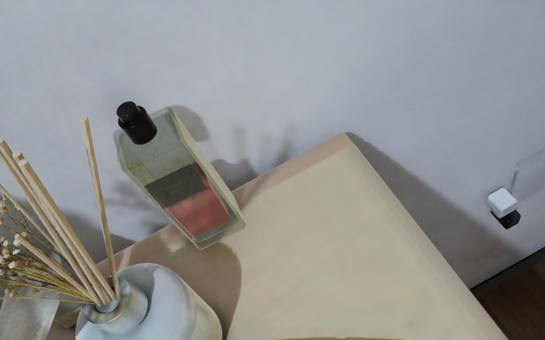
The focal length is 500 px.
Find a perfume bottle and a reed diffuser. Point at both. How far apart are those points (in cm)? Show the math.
Perfume bottle: at (175, 186), depth ≈ 34.5 cm
Reed diffuser: at (136, 297), depth ≈ 29.3 cm
Offset across the image ≈ 6.5 cm
Depth offset = 34.5 - 29.3 = 5.2 cm
Straight-line distance = √(offset across the image² + depth offset²) = √(6.5² + 5.2²) = 8.3 cm
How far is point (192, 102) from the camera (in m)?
0.378
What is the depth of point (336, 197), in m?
0.412
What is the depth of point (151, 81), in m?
0.349
